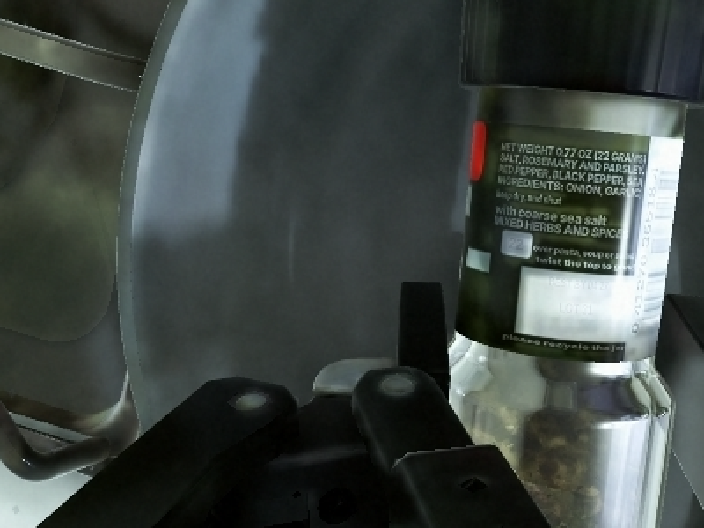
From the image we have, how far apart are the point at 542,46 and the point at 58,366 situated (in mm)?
191

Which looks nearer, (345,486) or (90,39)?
(345,486)

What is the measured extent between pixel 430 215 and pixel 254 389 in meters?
0.082

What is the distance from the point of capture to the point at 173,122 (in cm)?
16.2

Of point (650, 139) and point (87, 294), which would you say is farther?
point (87, 294)

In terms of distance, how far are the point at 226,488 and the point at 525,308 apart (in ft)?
0.193

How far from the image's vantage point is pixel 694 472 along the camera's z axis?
0.144 metres

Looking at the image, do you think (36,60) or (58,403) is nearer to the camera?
(36,60)

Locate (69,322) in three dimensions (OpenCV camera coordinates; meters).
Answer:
(-0.082, 0.017, 0.280)

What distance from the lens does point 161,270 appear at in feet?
0.551

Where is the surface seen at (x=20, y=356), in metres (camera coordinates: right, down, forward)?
(-0.096, 0.027, 0.280)

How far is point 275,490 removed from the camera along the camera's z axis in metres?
0.116

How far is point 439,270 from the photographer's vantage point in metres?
0.194

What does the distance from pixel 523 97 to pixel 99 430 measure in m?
0.168

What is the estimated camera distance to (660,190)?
5.67 inches

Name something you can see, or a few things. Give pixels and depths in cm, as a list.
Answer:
- stove burner grate (51,462): 23.2 cm

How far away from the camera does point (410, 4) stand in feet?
0.602

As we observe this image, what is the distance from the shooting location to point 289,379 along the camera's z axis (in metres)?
0.193
